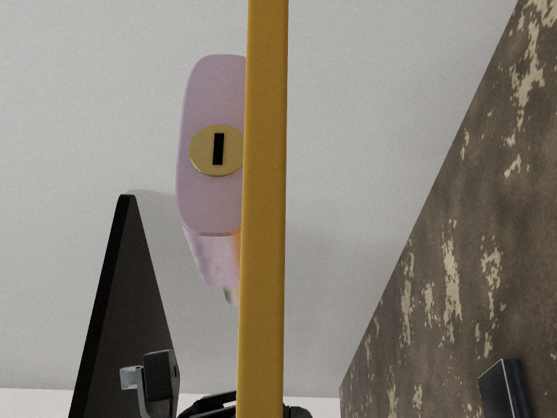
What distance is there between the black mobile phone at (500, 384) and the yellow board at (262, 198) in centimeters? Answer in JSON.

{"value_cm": 63.2}

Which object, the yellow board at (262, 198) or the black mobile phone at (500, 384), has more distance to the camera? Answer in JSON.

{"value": "black mobile phone"}

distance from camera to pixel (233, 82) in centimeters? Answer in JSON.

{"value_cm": 14.9}

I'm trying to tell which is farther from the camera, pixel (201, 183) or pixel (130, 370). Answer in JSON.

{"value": "pixel (130, 370)"}

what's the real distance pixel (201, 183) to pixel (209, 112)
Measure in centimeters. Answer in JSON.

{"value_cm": 2.1}

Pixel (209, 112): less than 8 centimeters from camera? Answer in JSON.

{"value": false}

